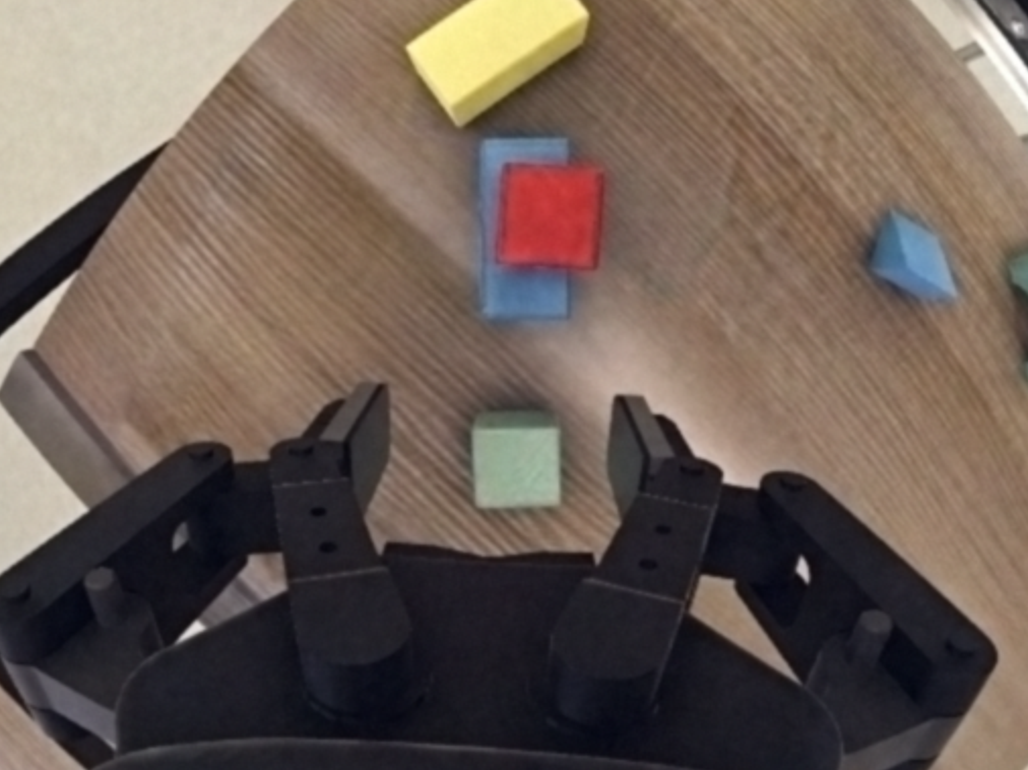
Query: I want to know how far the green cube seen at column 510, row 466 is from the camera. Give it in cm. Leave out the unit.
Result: 21.1
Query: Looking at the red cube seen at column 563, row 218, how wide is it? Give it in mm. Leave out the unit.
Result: 29
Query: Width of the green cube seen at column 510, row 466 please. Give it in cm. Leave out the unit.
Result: 3.0
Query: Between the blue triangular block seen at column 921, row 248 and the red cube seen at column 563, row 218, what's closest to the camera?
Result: red cube
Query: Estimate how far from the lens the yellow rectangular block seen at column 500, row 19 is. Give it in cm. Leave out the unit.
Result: 20.0
